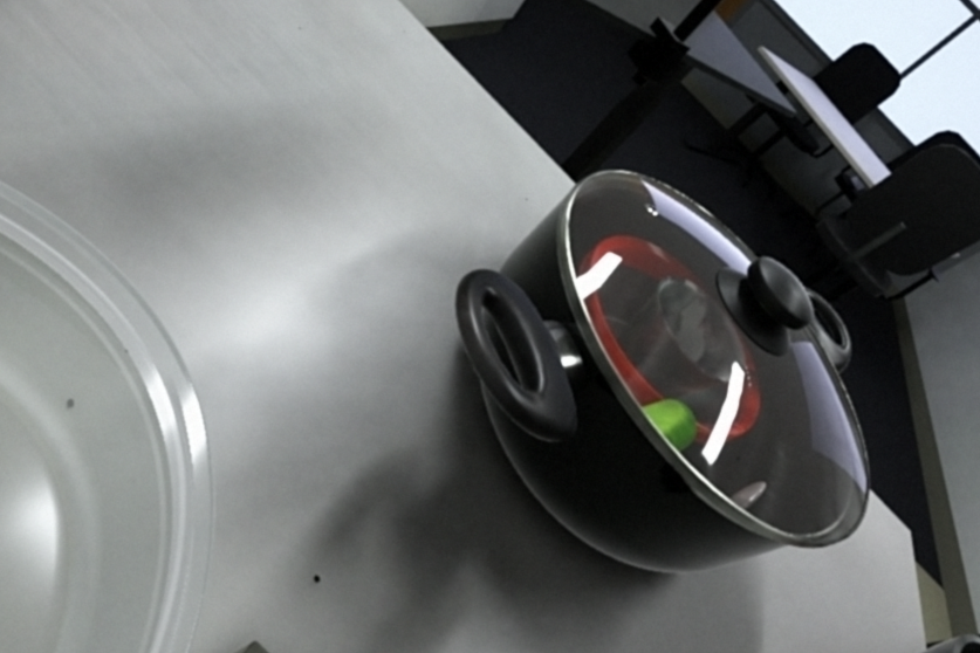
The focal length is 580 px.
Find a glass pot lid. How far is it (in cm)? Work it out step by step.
Position in the image: (692, 294)
Edge pixels: (597, 172), (842, 540)
Apparent size = √((842 − 597)² + (540 − 172)²) = 442 px
Real size ≈ 24.0 cm
Distance from the camera = focal length × real size ÷ apparent size = 580 × 24.0 ÷ 442 = 31.5 cm
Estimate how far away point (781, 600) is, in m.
0.414
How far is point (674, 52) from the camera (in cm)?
100.1
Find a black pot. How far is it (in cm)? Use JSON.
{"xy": [566, 384], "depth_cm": 24.7}
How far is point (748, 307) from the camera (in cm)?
31.9
